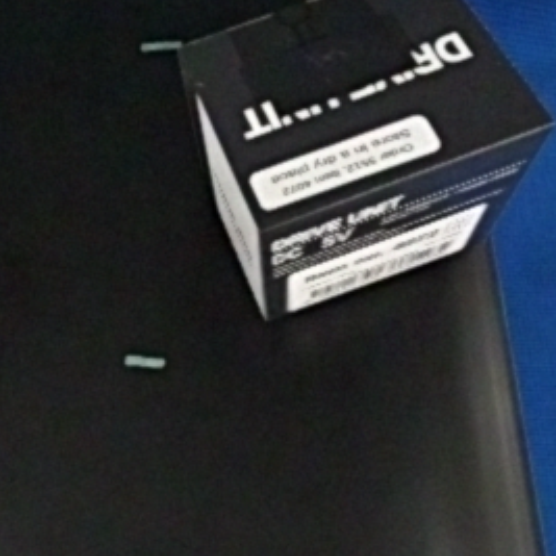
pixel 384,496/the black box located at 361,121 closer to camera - the black box located at 361,121
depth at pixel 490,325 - 7.5 in
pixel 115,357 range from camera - 7.0 in
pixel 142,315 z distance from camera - 7.2 in
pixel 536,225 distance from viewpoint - 10.9 in
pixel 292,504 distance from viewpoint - 6.6 in
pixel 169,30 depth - 8.5 in
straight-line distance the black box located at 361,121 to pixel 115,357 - 3.3 in
